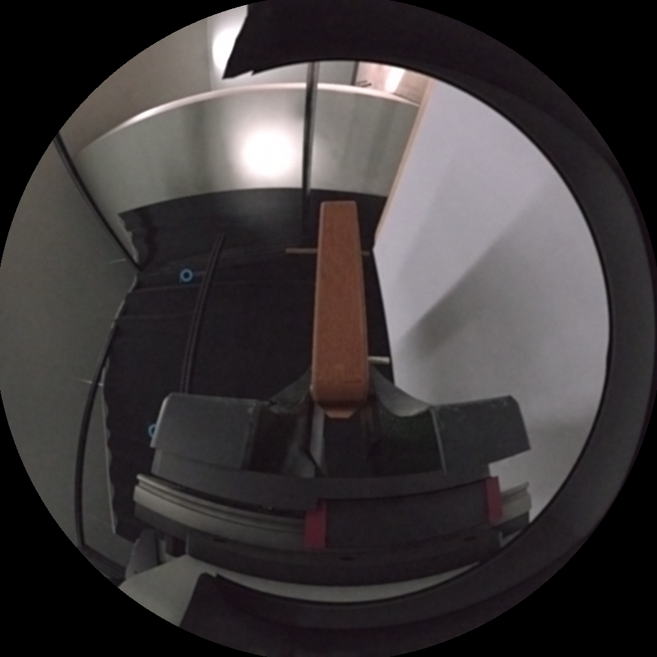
1. Does the camera see the point at <240, 372> at a greater distance than the point at <257, 286>? True or false?
false
2. Does the camera see the point at <473, 176> at a greater distance than the point at <145, 335>? True or false?
false
3. Does the camera see the point at <321, 534> at a greater distance than the point at <181, 341>? True or false?
false
4. How far does the point at <403, 251> lie from the point of view of this shot? I need it in millimetres. Number only.
294
5. How far is it from the point at <240, 372> over to the point at <473, 176>? I need it in millimetres. Number only.
1203
6. Estimate the true distance between the point at <321, 534> and the point at <403, 251>. I need it in millimetres. Number only.
321
7. how far away is the point at <145, 335> from the point at <257, 286>
I need it in millimetres. Number only.
808
